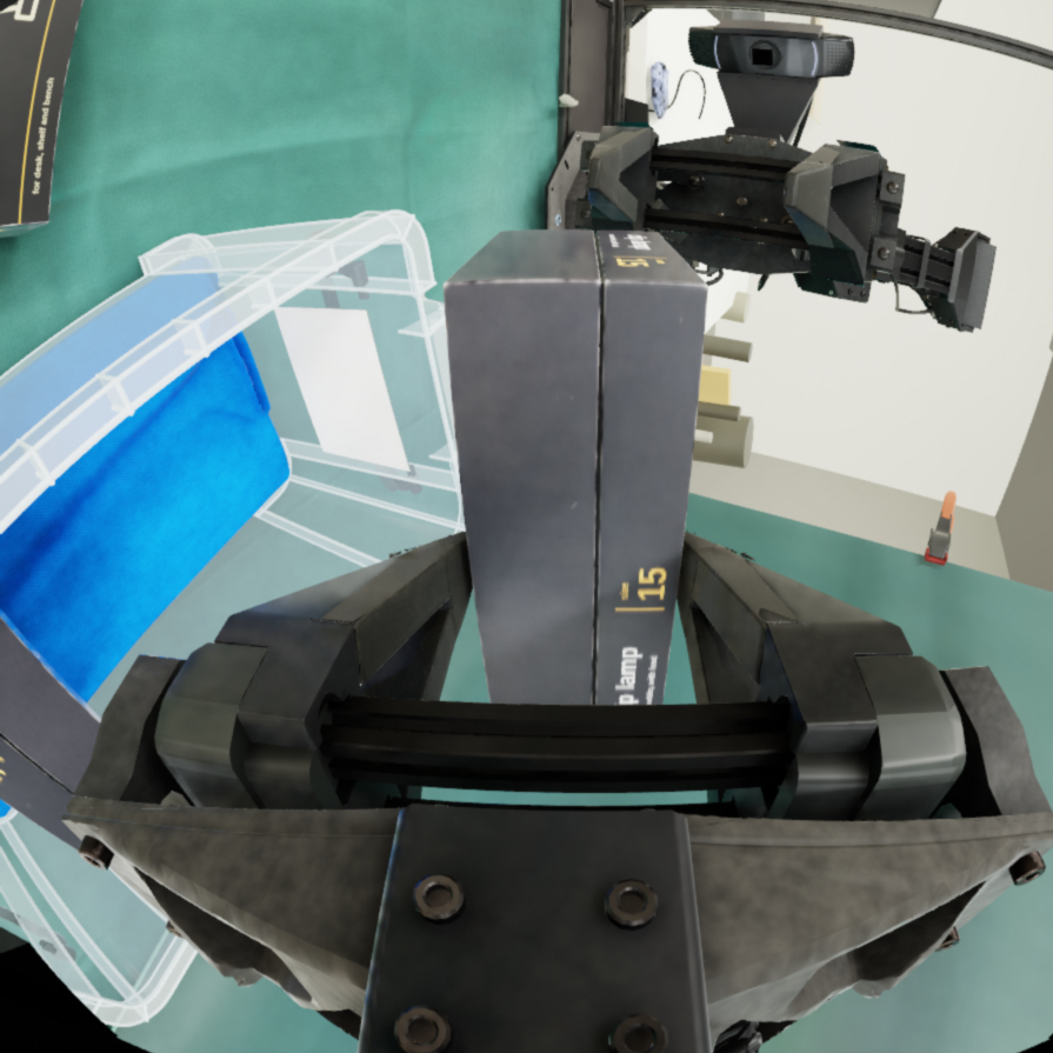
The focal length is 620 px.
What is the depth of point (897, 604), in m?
0.744
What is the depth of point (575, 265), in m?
0.124
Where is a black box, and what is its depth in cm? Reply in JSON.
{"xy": [542, 367], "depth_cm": 12.0}
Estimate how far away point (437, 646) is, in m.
0.134
